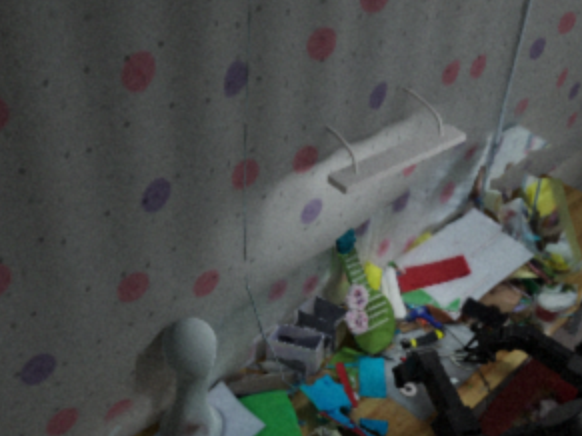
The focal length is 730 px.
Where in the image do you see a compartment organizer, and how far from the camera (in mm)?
[301, 355], 2277 mm

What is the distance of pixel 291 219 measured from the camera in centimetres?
214.5

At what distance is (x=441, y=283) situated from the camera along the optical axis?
2630 millimetres

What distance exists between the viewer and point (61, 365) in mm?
1772

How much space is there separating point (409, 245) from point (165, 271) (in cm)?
120.1

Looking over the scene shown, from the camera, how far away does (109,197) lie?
64.37 inches

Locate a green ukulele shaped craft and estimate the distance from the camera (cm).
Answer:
(361, 315), 233.8 cm

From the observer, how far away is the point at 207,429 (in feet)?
6.780

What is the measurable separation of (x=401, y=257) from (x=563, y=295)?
0.599 metres

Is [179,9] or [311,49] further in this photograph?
[311,49]

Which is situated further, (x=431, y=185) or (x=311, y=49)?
(x=431, y=185)

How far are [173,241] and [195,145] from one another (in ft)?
0.886

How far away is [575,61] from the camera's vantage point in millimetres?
3048

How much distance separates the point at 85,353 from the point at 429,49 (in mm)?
1359

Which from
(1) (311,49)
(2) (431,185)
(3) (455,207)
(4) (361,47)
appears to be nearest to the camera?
(1) (311,49)

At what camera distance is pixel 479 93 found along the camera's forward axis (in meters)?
2.615

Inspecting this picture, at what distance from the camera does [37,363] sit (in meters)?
1.717

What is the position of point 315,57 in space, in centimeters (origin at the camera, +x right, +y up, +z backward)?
(6.3, 41.3, -187.0)

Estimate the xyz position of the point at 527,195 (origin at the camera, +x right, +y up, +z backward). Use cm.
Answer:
(95.2, 9.3, -289.9)

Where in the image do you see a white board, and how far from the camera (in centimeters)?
[479,229], 279.5 centimeters
